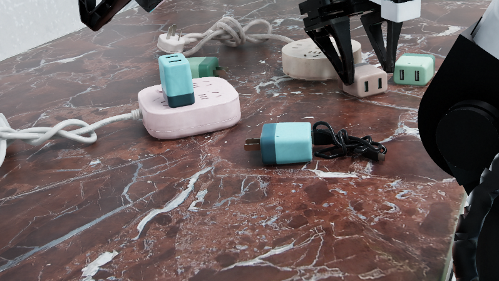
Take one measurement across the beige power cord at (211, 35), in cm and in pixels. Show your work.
Physical size ≈ 16.6 cm
Edges: (157, 43), (271, 27)
Size in the image = √((271 - 157)² + (43 - 27)²) = 115 px
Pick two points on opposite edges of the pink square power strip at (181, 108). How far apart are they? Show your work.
Physical size ≈ 11.1 cm
Edges: (132, 117), (239, 99)
Size in the image = √((239 - 132)² + (117 - 99)²) = 109 px
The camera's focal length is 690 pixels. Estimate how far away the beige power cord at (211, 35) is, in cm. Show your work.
Distance from the camera = focal length × physical size / size in the image = 690 × 16.6 / 115 = 99.6 cm
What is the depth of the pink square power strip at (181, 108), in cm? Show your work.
Distance from the camera = focal length × physical size / size in the image = 690 × 11.1 / 109 = 70.3 cm
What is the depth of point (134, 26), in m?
1.166
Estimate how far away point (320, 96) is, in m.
0.784
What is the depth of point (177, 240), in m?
0.510
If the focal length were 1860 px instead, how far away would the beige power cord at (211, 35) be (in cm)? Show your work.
Distance from the camera = focal length × physical size / size in the image = 1860 × 16.6 / 115 = 268.5 cm
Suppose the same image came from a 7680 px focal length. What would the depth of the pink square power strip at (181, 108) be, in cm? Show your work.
Distance from the camera = focal length × physical size / size in the image = 7680 × 11.1 / 109 = 782.1 cm
